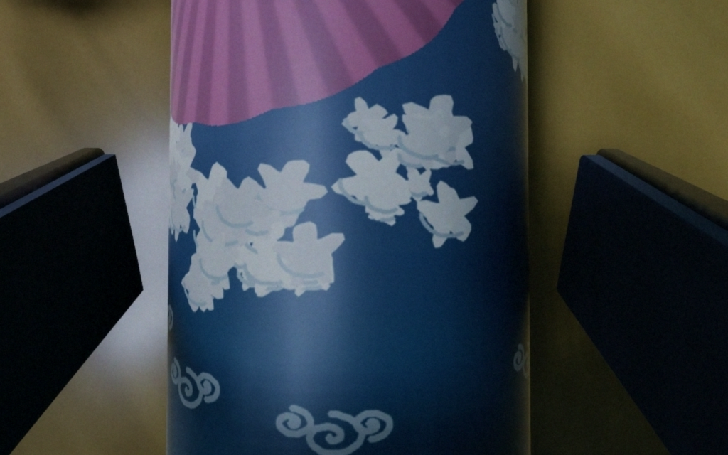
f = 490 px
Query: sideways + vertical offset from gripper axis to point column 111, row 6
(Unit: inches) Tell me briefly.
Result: You'd move 2.5in to the left and 1.5in up.
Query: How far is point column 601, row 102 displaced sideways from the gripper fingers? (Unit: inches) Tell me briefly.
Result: Approximately 2.6in to the right.
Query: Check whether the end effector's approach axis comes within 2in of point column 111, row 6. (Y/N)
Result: N
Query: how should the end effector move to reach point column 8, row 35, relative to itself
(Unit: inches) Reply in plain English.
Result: 3.6in to the left, 1.3in up and 2.0in forward to reach point column 8, row 35.
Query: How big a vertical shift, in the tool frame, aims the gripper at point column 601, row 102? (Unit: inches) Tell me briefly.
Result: 0.6in up relative to the gripper axis.
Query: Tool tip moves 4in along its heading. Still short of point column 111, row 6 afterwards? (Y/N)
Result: N
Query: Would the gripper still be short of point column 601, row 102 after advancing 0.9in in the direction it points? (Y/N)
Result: Y
